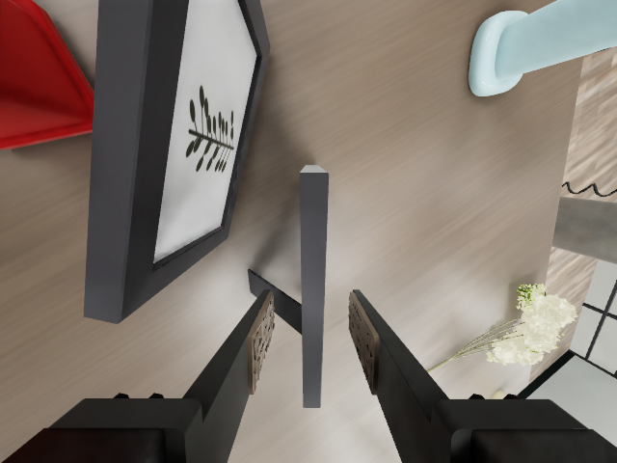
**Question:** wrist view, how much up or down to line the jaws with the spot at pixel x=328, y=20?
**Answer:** Up 0.208 meters.

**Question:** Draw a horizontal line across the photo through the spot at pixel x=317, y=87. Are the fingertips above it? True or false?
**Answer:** False.

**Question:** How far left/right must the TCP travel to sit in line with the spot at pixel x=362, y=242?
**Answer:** Right 0.063 meters.

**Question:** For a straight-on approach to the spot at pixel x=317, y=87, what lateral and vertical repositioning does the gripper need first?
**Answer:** Right 0.006 meters / up 0.165 meters.

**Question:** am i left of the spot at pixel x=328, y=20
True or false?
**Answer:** True.

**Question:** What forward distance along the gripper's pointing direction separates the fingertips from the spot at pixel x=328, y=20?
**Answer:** Roughly 0.050 meters.

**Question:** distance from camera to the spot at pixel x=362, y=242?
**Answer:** Roughly 0.236 meters.

